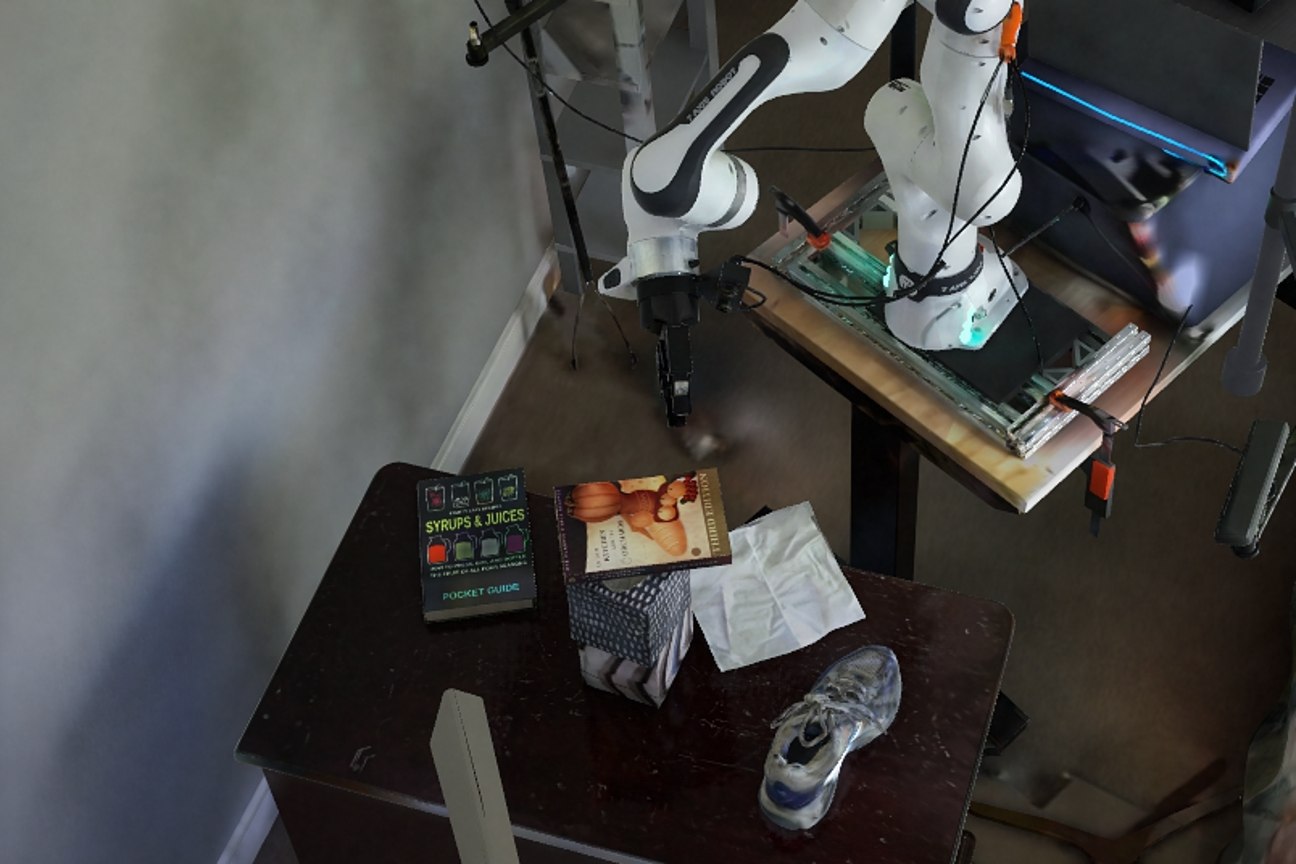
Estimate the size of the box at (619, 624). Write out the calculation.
True size ≈ 13.7 cm
Edges: (570, 631), (680, 617)
Size in the image = sqrt((680 - 570)^2 + (631 - 617)^2) = 111 px
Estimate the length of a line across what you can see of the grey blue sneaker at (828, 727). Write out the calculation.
True size ≈ 27.0 cm
Edges: (764, 813), (889, 648)
Size in the image = sqrt((889 - 764)^2 + (813 - 648)^2) = 207 px
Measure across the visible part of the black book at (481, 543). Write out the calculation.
True size ≈ 14.7 cm
Edges: (420, 550), (530, 539)
Size in the image = sqrt((530 - 420)^2 + (550 - 539)^2) = 111 px
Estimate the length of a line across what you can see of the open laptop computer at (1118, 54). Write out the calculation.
True size ≈ 39.1 cm
Edges: (1028, 15), (1276, 124)
Size in the image = sqrt((1276 - 1028)^2 + (124 - 15)^2) = 271 px
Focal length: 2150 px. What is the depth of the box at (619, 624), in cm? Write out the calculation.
Distance from the camera = focal length * true size / size in the image = 2150 * 13.7 / 111 = 265.4 cm
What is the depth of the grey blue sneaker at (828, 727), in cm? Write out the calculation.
Distance from the camera = focal length * true size / size in the image = 2150 * 27.0 / 207 = 280.4 cm
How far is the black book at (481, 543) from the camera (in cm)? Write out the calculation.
Distance from the camera = focal length * true size / size in the image = 2150 * 14.7 / 111 = 284.7 cm
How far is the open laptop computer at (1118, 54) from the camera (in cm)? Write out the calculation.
Distance from the camera = focal length * true size / size in the image = 2150 * 39.1 / 271 = 310.2 cm
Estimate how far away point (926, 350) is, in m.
3.086
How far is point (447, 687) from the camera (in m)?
2.802
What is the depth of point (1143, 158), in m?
3.085
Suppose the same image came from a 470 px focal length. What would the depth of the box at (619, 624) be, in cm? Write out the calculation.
Distance from the camera = focal length * true size / size in the image = 470 * 13.7 / 111 = 58.0 cm
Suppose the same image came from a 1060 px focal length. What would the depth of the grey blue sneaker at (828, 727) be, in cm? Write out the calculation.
Distance from the camera = focal length * true size / size in the image = 1060 * 27.0 / 207 = 138.3 cm
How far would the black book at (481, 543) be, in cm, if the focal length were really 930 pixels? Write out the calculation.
Distance from the camera = focal length * true size / size in the image = 930 * 14.7 / 111 = 123.2 cm
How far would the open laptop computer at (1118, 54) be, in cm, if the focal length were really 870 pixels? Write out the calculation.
Distance from the camera = focal length * true size / size in the image = 870 * 39.1 / 271 = 125.5 cm
